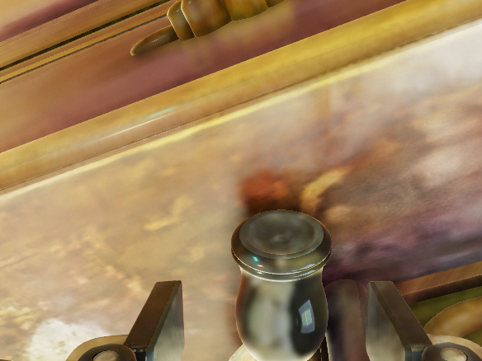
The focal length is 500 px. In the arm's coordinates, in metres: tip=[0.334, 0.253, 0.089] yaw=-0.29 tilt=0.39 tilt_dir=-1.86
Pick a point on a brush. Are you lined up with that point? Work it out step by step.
Brush: pixel (283, 321)
Spot straight below the gripper: (271, 200)
Error right in the image ~ 0.004 m
Error up in the image ~ -0.026 m
Image right, in the arm's axes = (cos(yaw), sin(yaw)) = (cos(-0.29), sin(-0.29)) = (0.958, -0.286)
Image up, in the arm's axes = (-sin(yaw), cos(yaw)) = (0.286, 0.958)
Move = error right * image right + error up * image up = 0.004 * (0.958, -0.286) + (-0.026) * (0.286, 0.958) = (-0.004, -0.026) m
Target = tip + move = (0.334, 0.253) + (-0.004, -0.026) = (0.330, 0.227) m
Length of the move = sqrt((-0.004)**2 + (-0.026)**2) = 0.026 m
Lined up (within 0.02 m)? 0.026 >= 0.02, so no
